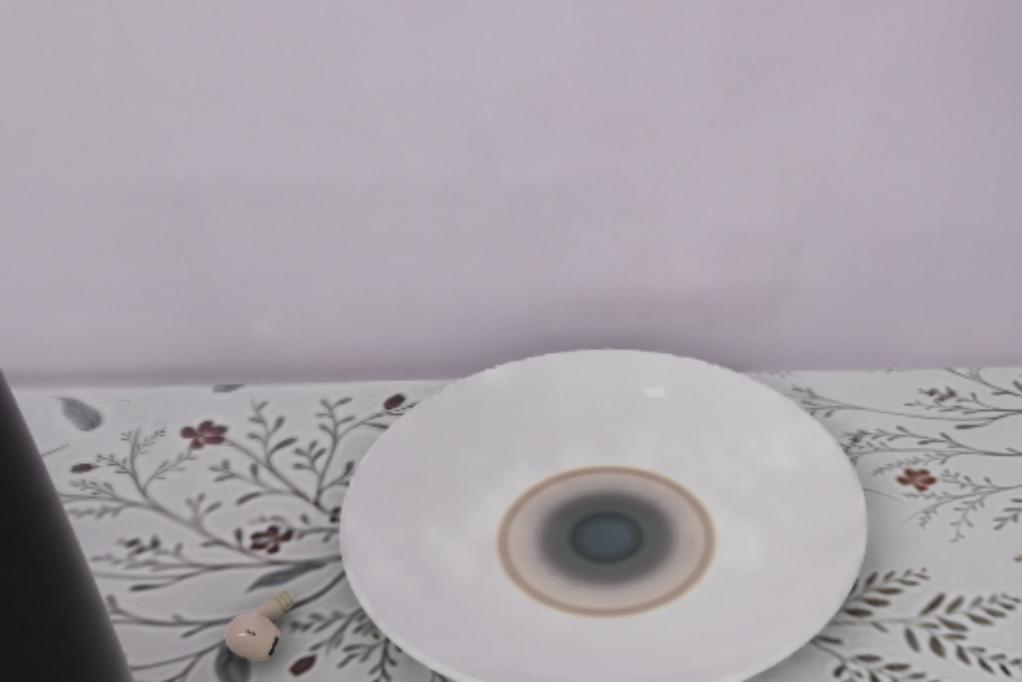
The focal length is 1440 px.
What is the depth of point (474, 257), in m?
0.62
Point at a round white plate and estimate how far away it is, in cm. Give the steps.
Location: (530, 588)
Endpoints: (340, 530), (867, 530)
Apparent size = 867 - 340 = 527 px
True size: about 19.5 cm
Distance from the camera = focal length * true size / apparent size = 1440 * 19.5 / 527 = 53.3 cm
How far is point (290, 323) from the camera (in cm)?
63.6
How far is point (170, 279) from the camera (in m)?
0.62
